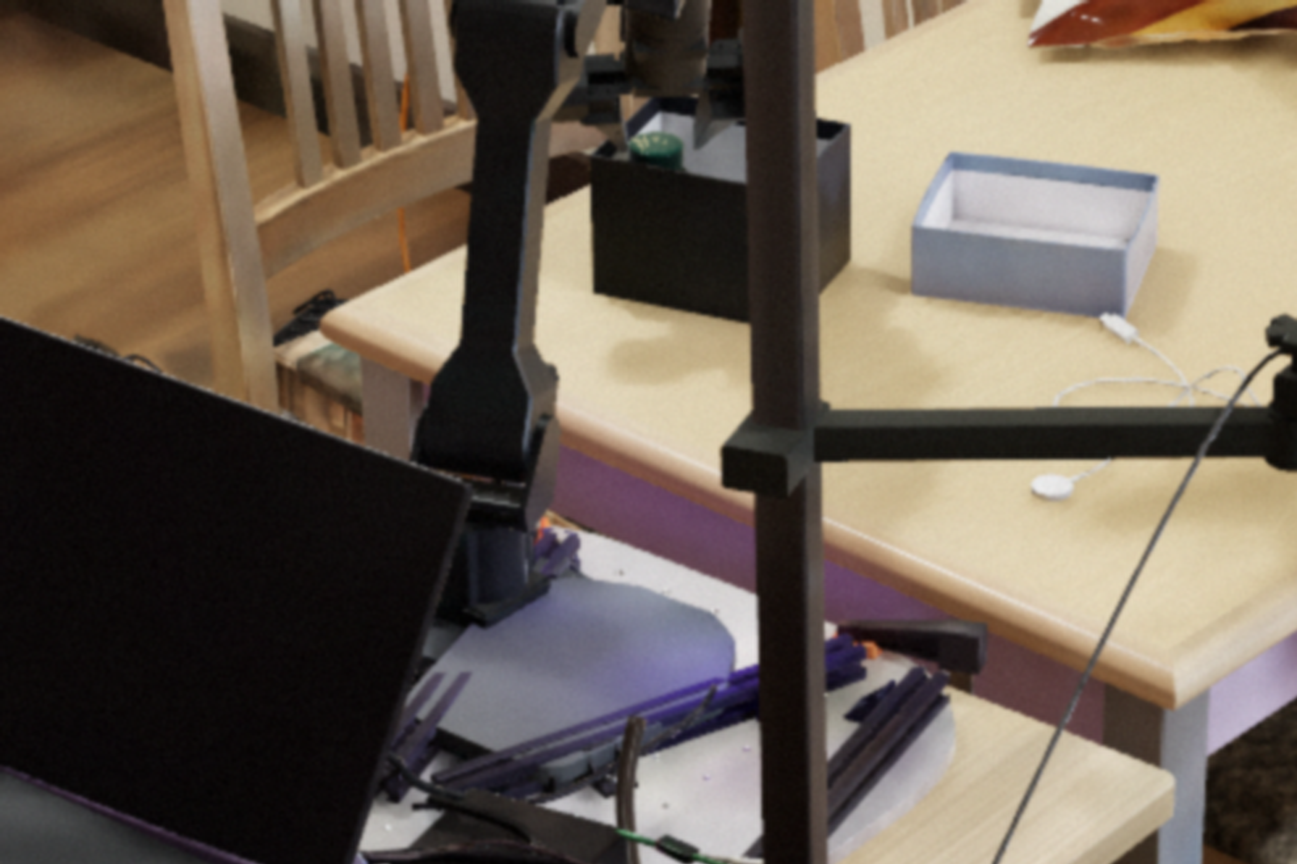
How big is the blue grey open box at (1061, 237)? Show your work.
True size ≈ 17.7 cm
Edge pixels: (914, 220), (1154, 249)
Apparent size = √((1154 - 914)² + (249 - 220)²) = 242 px
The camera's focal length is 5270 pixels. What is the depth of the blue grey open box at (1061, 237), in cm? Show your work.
Distance from the camera = focal length × true size / apparent size = 5270 × 17.7 / 242 = 385.5 cm
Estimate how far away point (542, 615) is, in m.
3.37
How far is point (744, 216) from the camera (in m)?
3.67
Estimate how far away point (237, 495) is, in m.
2.94
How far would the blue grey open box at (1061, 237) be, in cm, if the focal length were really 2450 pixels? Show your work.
Distance from the camera = focal length × true size / apparent size = 2450 × 17.7 / 242 = 179.2 cm
